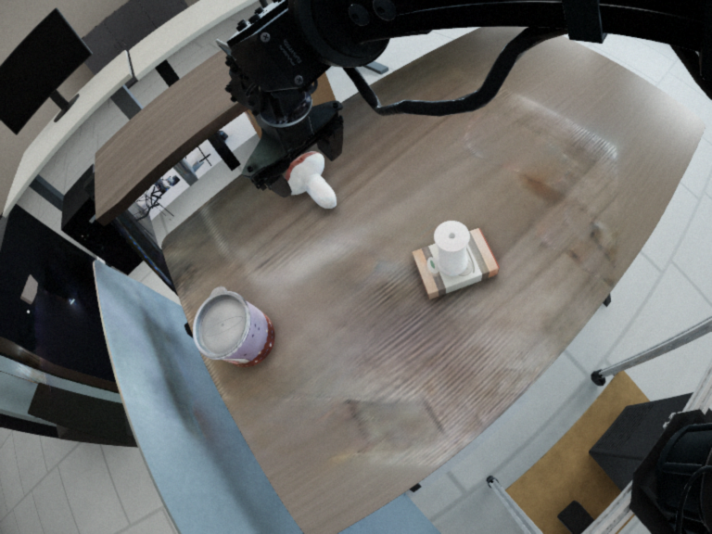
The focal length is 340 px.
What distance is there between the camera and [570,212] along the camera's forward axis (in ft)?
1.043

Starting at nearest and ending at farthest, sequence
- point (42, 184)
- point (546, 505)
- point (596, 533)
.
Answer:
point (596, 533) → point (546, 505) → point (42, 184)

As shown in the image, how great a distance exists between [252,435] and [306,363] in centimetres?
9.4

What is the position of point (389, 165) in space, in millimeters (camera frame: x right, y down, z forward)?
(42, -125, 405)

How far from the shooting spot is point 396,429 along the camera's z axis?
0.274 meters

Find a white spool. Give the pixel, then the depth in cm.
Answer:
[447, 234], 27.4 cm

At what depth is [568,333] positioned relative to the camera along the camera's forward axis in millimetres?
269

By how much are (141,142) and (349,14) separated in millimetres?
377

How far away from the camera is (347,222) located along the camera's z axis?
0.383 meters

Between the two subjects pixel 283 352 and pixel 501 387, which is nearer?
pixel 501 387

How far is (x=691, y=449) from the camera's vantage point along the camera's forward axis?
14.8 centimetres

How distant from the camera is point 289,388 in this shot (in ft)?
1.032

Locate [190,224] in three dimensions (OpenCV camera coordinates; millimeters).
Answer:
(-242, -62, 455)

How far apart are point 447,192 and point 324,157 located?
174 millimetres

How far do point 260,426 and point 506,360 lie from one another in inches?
9.56

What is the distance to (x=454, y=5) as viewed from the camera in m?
0.074

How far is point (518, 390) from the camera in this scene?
261 mm

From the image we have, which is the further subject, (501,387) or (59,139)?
(59,139)
